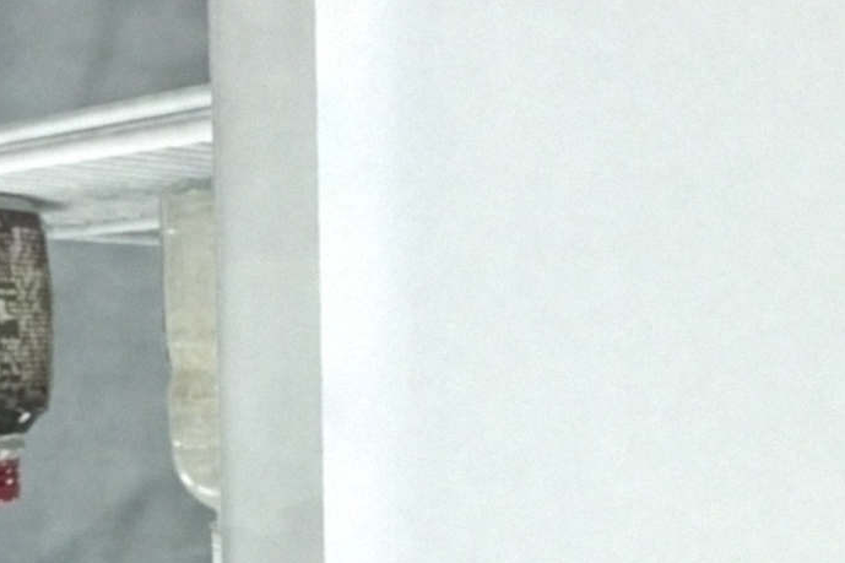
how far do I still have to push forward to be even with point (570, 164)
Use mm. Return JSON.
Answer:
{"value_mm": 155}
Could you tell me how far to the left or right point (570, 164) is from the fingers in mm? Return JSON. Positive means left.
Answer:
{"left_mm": -61}
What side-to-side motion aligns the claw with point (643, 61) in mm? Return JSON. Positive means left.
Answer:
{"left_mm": -77}
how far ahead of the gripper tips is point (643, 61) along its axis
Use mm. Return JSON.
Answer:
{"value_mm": 177}
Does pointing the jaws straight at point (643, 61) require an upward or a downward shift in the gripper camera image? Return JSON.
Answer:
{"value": "up"}
